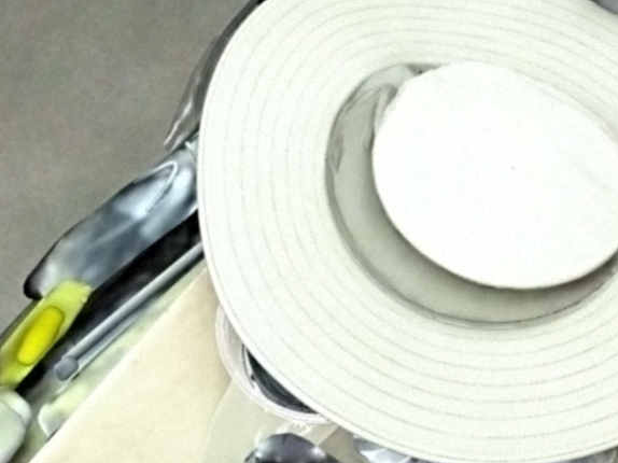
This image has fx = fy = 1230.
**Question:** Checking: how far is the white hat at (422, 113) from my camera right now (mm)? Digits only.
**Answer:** 712

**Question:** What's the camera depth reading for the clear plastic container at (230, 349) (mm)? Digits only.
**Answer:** 744

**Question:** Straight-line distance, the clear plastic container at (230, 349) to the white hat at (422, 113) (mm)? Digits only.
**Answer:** 183

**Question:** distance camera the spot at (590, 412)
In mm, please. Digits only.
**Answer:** 706

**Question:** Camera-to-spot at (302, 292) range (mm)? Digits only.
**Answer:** 709

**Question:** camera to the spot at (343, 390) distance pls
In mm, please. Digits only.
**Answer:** 683

